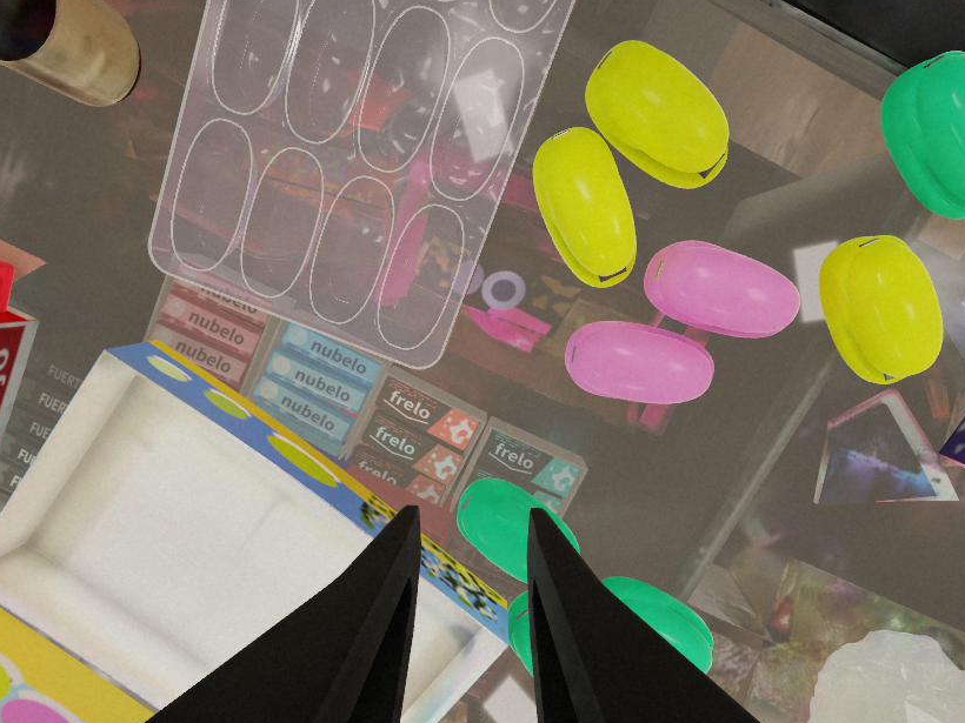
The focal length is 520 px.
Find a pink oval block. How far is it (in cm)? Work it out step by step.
Position in the image: (649, 368)
Endpoints: (566, 350), (712, 375)
Span in pixels = √((712 - 566)² + (375 - 350)²) = 148 px
Actual span ≈ 5.6 cm
Depth = focal length · actual span / span in pixels = 520 · 5.6 / 148 = 19.7 cm
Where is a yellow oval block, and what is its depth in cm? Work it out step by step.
Position in the image: (598, 203)
Endpoints: (558, 132), (613, 284)
Span in pixels = √((613 - 558)² + (284 - 132)²) = 162 px
Actual span ≈ 5.9 cm
Depth = focal length · actual span / span in pixels = 520 · 5.9 / 162 = 18.9 cm
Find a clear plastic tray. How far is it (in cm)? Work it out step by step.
Position in the image: (401, 75)
Endpoints: (197, 37), (518, 157)
Span in pixels = √((518 - 197)² + (157 - 37)²) = 343 px
Actual span ≈ 12.4 cm
Depth = focal length · actual span / span in pixels = 520 · 12.4 / 343 = 18.8 cm
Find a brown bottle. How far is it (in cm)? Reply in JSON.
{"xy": [52, 32], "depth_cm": 16.2}
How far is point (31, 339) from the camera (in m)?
0.225
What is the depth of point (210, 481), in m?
0.236
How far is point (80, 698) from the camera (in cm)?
21.1
